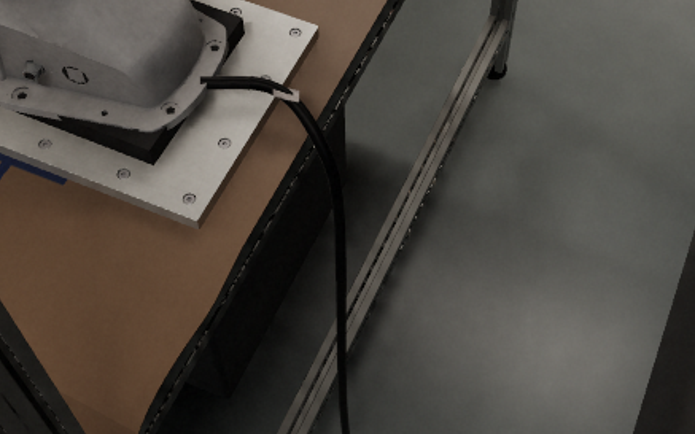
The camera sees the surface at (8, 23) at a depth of 2.9 feet.
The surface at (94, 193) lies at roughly 3.1 feet from the camera.
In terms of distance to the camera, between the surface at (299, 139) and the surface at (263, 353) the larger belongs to the surface at (263, 353).
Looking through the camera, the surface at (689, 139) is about 6.4 feet away.
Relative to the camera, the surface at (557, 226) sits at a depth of 6.1 feet.
